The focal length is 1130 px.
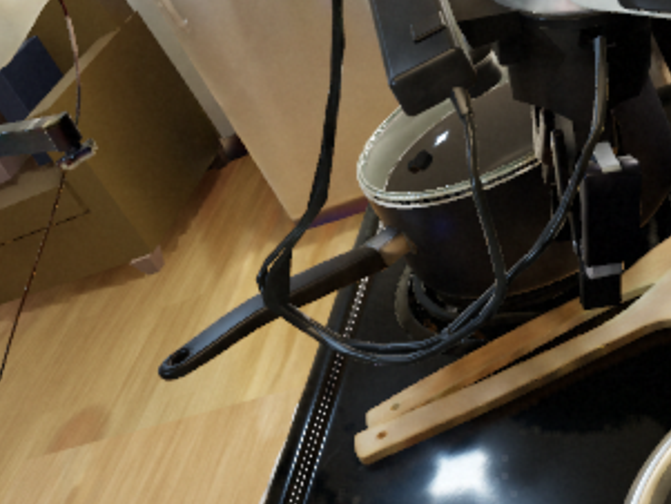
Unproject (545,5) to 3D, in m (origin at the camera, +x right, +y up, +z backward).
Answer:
(0.099, 0.116, -0.539)

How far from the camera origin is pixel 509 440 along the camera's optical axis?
2.267 feet

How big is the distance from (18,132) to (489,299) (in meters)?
0.591

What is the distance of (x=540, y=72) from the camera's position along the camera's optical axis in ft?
1.871

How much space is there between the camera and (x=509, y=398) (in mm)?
716

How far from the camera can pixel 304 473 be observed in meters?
0.761

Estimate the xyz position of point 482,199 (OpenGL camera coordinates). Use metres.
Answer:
(0.064, 0.023, -0.497)

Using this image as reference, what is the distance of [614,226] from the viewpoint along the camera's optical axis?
57.2 centimetres

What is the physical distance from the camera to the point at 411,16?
1.844 ft

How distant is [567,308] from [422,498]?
6.38 inches

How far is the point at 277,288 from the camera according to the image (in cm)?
58.0

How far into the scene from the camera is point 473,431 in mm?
714

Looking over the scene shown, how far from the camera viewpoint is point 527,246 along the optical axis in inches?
29.26

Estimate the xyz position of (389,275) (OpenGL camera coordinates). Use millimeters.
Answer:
(43, -19, -924)
